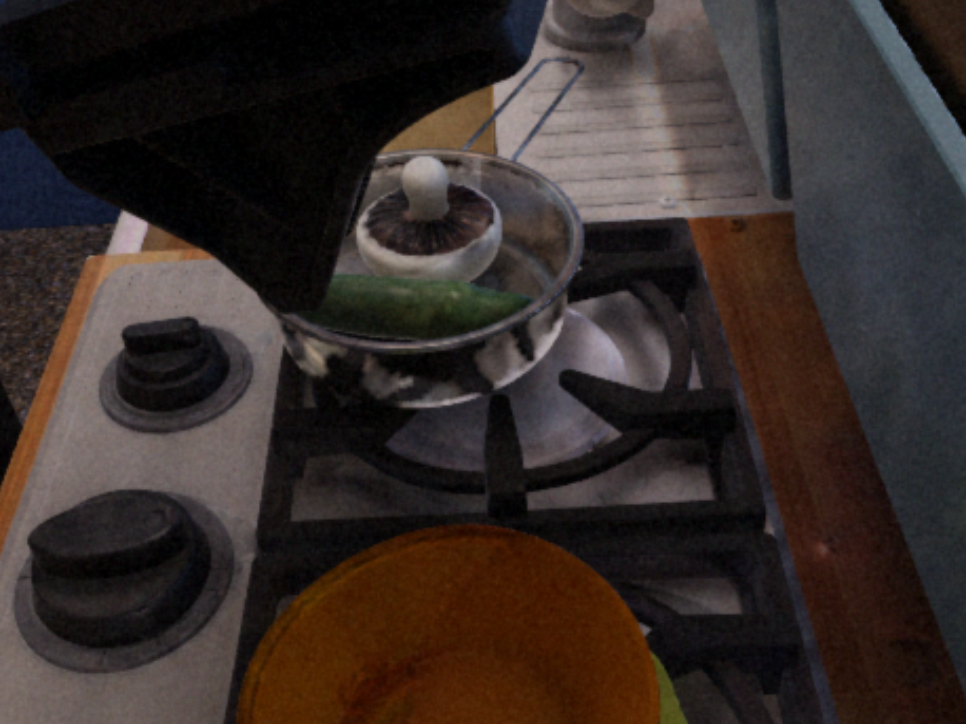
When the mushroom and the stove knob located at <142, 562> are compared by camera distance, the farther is the mushroom.
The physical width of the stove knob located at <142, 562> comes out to 4.7 cm.
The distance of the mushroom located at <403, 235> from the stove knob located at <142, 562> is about 12.0 cm.
